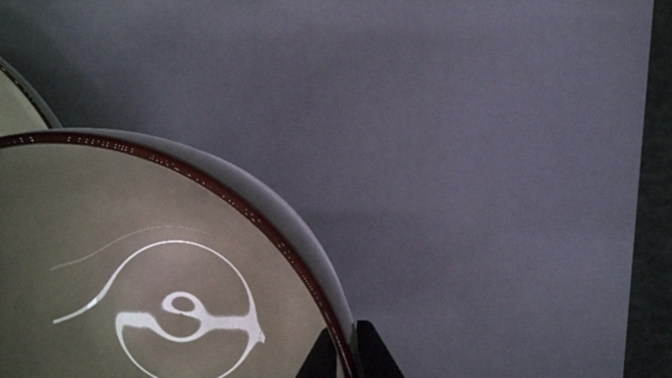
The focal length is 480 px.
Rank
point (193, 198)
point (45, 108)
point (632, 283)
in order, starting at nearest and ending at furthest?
point (193, 198) < point (45, 108) < point (632, 283)

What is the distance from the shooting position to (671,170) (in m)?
0.762

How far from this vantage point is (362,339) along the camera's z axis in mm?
96

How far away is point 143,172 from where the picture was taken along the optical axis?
126mm

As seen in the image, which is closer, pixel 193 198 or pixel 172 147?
pixel 172 147

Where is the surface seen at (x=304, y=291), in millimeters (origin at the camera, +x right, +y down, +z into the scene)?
(-9, 28, 132)

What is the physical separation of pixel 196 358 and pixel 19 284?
0.054 meters

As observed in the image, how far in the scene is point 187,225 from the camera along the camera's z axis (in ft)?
0.463

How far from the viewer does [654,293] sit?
787 millimetres

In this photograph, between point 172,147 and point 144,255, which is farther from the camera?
point 144,255

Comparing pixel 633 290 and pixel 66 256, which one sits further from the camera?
pixel 633 290

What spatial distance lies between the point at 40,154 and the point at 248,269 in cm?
6.3

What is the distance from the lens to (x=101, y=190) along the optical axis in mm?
131

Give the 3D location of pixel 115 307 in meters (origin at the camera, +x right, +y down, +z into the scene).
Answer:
(-0.068, 0.037, 0.148)

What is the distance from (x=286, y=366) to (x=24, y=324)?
3.02 inches

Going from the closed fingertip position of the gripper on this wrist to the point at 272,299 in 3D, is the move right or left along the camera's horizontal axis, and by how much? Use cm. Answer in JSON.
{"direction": "left", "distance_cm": 2.1}

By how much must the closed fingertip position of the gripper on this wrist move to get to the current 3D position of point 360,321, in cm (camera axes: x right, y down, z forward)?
(0.3, -0.7, -0.6)

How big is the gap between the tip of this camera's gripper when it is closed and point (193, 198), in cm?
5.8

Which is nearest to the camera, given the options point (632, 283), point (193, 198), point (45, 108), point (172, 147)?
point (172, 147)

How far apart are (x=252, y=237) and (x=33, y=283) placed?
6.5cm

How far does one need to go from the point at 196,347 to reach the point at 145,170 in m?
0.059

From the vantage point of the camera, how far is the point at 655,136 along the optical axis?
29.85 inches

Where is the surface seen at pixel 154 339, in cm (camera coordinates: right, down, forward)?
(-5.6, 4.7, 14.8)

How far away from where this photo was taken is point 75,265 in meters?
0.142

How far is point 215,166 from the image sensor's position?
0.092 meters

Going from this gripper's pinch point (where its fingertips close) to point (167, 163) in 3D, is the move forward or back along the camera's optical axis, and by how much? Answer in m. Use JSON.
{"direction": "back", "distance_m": 0.026}

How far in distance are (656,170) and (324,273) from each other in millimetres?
847
